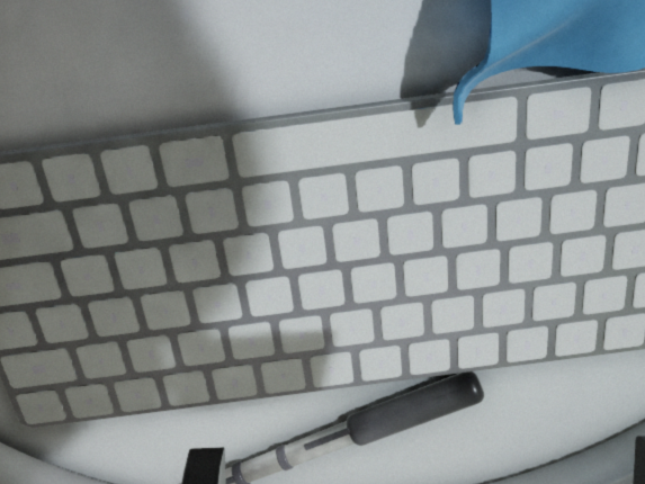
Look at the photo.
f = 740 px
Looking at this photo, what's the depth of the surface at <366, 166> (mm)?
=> Estimated at 246 millimeters.
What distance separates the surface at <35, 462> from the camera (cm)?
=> Somewhere near 30.5 centimeters.
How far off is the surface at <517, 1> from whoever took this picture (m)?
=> Looks like 0.197 meters.
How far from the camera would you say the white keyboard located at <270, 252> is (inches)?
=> Approximately 10.2 inches.
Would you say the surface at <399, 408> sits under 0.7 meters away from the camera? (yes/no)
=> Yes
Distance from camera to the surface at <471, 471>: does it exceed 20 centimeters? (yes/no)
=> Yes
